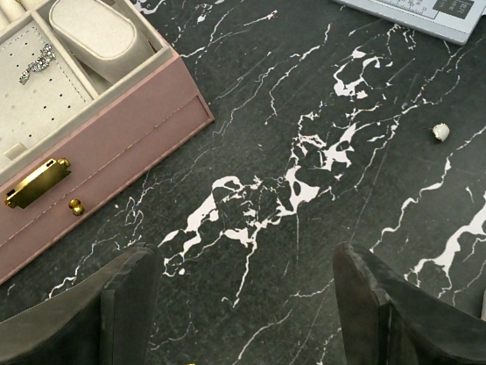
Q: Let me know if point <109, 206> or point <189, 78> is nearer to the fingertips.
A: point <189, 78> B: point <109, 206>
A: A
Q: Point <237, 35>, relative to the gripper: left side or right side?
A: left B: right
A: A
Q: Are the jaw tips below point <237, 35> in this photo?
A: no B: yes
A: B
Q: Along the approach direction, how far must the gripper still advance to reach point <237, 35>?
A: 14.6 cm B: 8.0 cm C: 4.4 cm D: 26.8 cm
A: D
